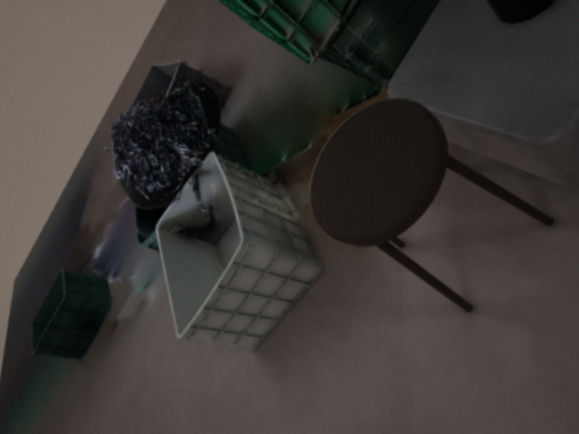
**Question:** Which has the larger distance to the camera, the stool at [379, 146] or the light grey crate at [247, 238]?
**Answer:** The light grey crate.

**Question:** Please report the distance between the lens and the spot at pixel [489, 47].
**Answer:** 0.9 m.

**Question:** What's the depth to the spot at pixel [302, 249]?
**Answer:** 1.4 m.

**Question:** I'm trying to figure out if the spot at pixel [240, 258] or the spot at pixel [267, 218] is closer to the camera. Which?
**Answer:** The spot at pixel [240, 258].

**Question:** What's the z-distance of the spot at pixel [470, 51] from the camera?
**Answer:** 0.9 m.

